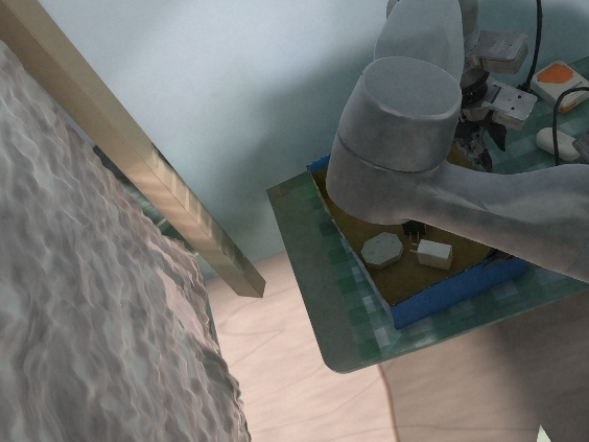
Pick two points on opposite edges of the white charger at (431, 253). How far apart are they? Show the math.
Physical span ≈ 5.7 cm
Opposite edges: (417, 250), (451, 258)
Apparent span = √((451 - 417)² + (258 - 250)²) = 35 px
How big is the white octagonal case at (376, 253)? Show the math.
Physical span ≈ 7.0 cm
Opposite edges: (364, 260), (399, 241)
Apparent span = √((399 - 364)² + (260 - 241)²) = 40 px
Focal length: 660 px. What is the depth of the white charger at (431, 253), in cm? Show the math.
Depth = focal length × physical span / apparent span = 660 × 5.7 / 35 = 107.5 cm
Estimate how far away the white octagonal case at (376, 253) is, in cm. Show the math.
Depth = focal length × physical span / apparent span = 660 × 7.0 / 40 = 115.5 cm
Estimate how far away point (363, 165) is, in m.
0.525
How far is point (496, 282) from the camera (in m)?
1.072
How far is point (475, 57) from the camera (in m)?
0.819
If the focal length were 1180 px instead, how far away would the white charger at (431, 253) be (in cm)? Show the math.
Depth = focal length × physical span / apparent span = 1180 × 5.7 / 35 = 192.2 cm
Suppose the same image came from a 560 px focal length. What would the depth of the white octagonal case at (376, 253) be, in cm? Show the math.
Depth = focal length × physical span / apparent span = 560 × 7.0 / 40 = 98.0 cm
